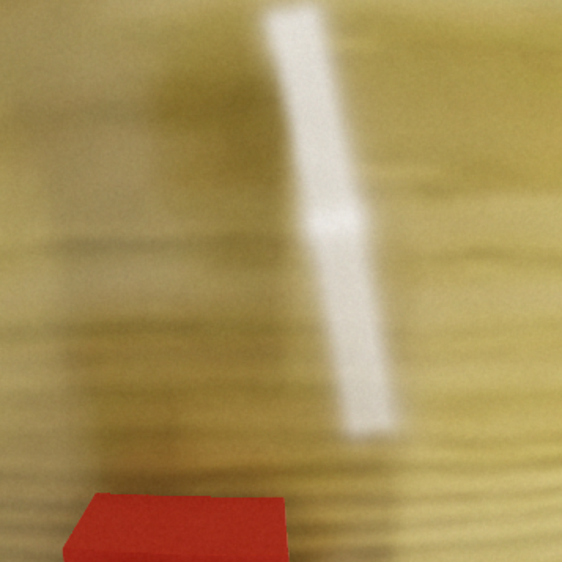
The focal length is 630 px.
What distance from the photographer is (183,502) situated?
9.5 cm

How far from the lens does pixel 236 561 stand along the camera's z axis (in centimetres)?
7.9

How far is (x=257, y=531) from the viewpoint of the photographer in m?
0.086

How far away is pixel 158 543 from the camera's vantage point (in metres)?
0.081

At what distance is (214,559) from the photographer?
0.258 feet
